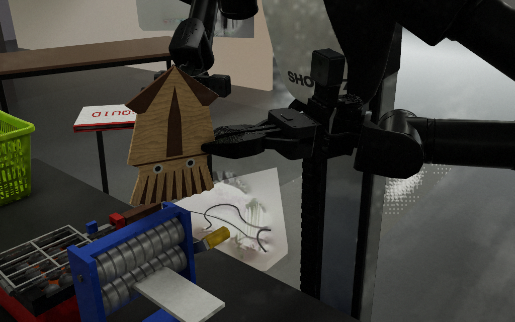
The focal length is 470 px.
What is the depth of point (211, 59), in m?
1.242
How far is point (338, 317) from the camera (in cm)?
78.9
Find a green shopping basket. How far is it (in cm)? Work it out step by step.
Location: (22, 125)
Edges: (17, 118), (17, 200)
Size in the image = 200 - 118 = 82 px
Actual size ≈ 20.3 cm
Depth = focal length · actual size / size in the image = 470 · 20.3 / 82 = 116.4 cm
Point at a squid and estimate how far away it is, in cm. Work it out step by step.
Location: (171, 157)
Edges: (132, 136), (213, 133)
Size in the image = √((213 - 132)² + (136 - 133)²) = 81 px
Actual size ≈ 11.5 cm
Depth = focal length · actual size / size in the image = 470 · 11.5 / 81 = 66.7 cm
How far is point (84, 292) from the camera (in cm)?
60.3
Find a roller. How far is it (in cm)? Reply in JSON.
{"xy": [115, 280], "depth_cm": 63.2}
